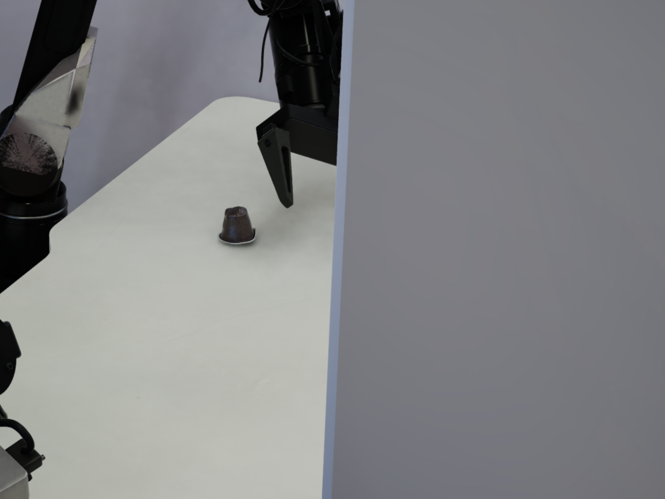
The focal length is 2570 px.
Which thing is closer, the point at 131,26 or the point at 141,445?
the point at 141,445

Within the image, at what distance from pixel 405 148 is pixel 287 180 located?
1.042 meters

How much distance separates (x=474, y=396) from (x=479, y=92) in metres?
0.159

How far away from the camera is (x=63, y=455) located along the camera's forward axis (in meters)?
2.022

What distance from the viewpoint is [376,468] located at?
53.61 inches

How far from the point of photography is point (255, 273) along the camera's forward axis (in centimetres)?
233.9

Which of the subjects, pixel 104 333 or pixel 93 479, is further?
pixel 104 333

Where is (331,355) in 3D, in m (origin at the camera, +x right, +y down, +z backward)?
(0.000, 0.056, -1.367)

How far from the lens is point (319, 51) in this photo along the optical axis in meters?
2.392

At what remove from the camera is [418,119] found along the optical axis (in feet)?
4.149

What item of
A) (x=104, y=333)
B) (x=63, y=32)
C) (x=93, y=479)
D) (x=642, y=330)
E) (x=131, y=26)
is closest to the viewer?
(x=642, y=330)

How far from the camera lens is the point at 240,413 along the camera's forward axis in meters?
2.095

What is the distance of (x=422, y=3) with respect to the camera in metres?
1.241

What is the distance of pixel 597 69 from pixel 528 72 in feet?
0.150

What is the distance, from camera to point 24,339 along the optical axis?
7.220 feet

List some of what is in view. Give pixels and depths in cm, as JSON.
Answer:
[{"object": "dark brown coffee capsule", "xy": [236, 233], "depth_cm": 238.6}]

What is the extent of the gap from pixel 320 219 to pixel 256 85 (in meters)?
0.324

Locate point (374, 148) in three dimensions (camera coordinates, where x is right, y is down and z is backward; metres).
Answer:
(0.021, -0.051, -1.296)
